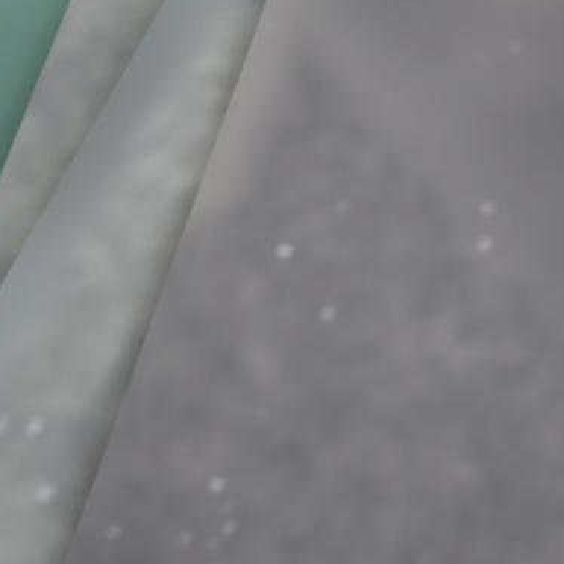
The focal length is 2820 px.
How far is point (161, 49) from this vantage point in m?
0.878

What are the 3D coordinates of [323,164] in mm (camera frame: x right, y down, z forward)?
(12, -35, 843)

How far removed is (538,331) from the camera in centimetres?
80.7

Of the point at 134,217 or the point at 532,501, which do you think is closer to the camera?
the point at 532,501

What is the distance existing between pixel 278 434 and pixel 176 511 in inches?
1.44

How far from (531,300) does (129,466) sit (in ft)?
0.410

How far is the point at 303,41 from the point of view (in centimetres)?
86.5

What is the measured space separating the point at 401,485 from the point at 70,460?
3.83 inches

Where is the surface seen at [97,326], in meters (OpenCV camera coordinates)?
(-0.054, 0.013, 0.832)

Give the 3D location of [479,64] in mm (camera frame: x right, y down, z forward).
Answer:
(60, -66, 854)

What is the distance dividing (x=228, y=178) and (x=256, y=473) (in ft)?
0.324

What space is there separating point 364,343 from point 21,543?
4.47 inches

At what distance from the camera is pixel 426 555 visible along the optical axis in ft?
2.549

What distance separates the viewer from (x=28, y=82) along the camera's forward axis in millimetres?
906

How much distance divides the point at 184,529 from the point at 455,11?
188 mm

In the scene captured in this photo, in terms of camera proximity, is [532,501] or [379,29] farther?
[379,29]

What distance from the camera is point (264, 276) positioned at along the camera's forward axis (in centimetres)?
82.6

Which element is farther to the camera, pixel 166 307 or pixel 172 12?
pixel 172 12

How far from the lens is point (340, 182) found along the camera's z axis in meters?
0.839

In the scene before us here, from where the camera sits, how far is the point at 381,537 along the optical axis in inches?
30.75

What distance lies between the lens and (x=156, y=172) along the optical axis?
2.808ft
